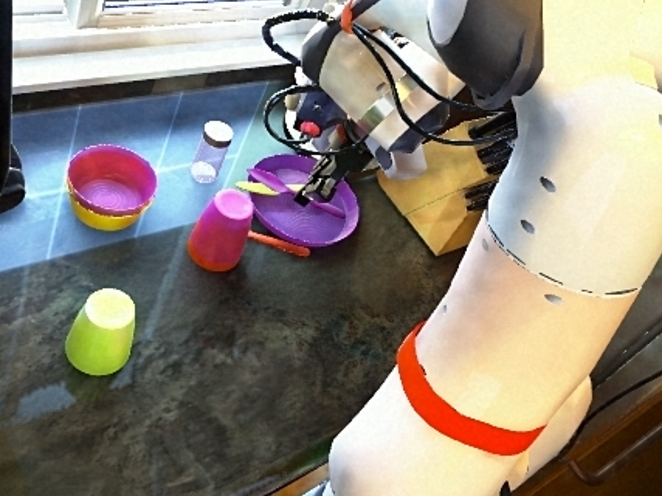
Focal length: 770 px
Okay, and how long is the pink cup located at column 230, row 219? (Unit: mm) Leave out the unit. 104
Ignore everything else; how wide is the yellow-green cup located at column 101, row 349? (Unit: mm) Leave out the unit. 71
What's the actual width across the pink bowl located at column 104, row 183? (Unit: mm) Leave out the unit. 119
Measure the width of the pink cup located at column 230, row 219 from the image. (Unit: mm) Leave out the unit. 68
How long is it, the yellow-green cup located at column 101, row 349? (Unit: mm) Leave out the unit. 102
